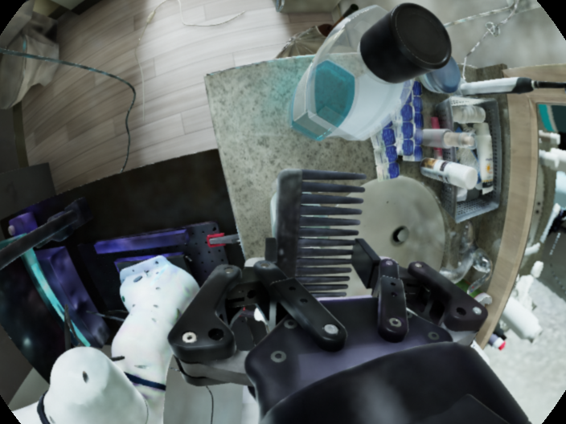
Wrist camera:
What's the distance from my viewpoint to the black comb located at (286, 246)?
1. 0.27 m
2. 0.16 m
2

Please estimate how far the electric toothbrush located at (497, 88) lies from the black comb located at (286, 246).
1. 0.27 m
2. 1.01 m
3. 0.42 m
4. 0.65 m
3

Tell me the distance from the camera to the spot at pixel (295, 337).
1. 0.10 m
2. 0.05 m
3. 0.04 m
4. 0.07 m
4

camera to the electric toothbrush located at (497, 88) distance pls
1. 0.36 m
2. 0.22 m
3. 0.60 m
2

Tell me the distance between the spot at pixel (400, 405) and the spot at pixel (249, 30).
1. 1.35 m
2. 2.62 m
1

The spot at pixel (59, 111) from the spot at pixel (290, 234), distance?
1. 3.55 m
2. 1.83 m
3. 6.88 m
2

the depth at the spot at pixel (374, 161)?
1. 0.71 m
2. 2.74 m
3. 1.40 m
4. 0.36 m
4

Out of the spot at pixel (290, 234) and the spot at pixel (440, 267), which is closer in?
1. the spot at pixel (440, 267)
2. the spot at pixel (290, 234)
2

